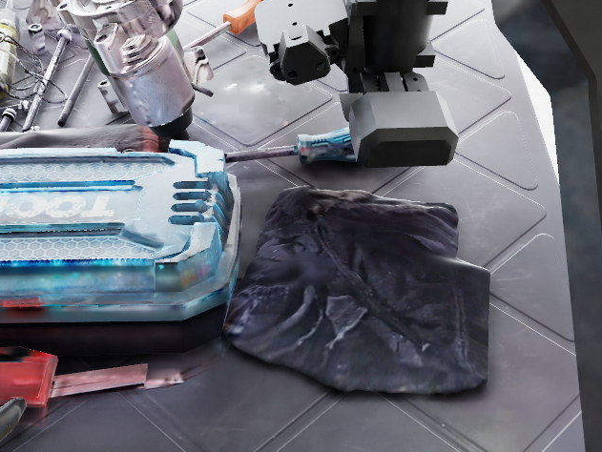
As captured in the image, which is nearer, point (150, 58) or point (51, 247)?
point (51, 247)

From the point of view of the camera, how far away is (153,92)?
0.66 metres

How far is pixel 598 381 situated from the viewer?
1.035ft

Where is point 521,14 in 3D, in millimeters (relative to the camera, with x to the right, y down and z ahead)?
(70, -67, 312)

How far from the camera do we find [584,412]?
33.0cm

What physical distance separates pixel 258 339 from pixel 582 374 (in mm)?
278

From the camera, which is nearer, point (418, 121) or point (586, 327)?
point (586, 327)

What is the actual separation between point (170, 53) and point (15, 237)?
17.4 centimetres

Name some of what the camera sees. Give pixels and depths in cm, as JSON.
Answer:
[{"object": "dark rag", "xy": [353, 298], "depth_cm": 59.5}, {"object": "caliper", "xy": [100, 379], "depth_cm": 56.1}, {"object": "blue nut driver", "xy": [316, 146], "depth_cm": 70.7}]

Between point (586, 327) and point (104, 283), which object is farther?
point (104, 283)

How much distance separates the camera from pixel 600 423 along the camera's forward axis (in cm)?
31.7

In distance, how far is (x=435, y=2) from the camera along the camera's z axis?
1.975 feet

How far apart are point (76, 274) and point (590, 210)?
0.32m

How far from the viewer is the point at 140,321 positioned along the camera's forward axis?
55.4 cm

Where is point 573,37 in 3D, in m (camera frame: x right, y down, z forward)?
(0.082, -0.056, 0.295)

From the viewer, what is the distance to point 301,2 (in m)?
0.63

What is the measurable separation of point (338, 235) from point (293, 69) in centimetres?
11.1

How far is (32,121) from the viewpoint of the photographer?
0.76 m
